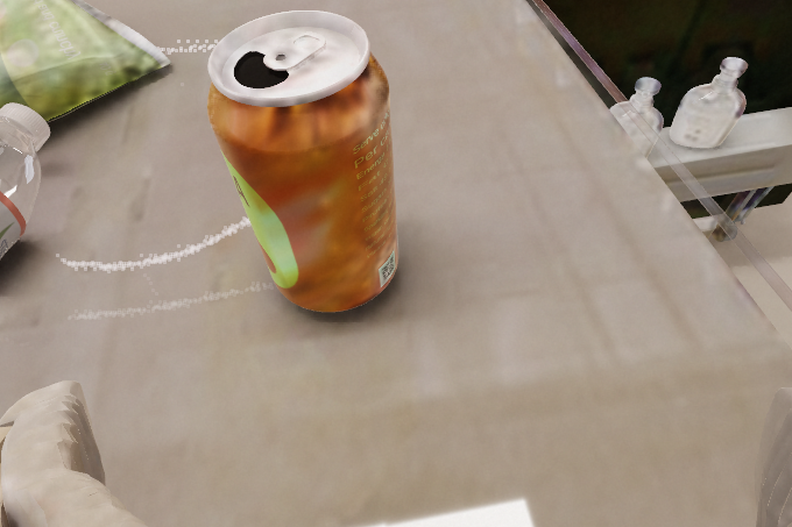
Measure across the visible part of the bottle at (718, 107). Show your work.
True span ≈ 8.9 cm
Opposite edges: (691, 89), (737, 120)
Apparent span = √((737 - 691)² + (120 - 89)²) = 55 px
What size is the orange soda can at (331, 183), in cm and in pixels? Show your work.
True span ≈ 12.4 cm
Opposite edges: (265, 16), (376, 296)
Apparent span = √((376 - 265)² + (296 - 16)²) = 301 px
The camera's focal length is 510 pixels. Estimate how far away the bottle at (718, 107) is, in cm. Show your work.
Distance from the camera = focal length · true span / apparent span = 510 · 8.9 / 55 = 82.5 cm
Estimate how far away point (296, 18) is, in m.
0.186
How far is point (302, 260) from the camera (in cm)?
20.8
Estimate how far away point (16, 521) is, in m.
0.069
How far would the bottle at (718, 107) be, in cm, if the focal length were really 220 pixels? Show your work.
Distance from the camera = focal length · true span / apparent span = 220 · 8.9 / 55 = 35.6 cm
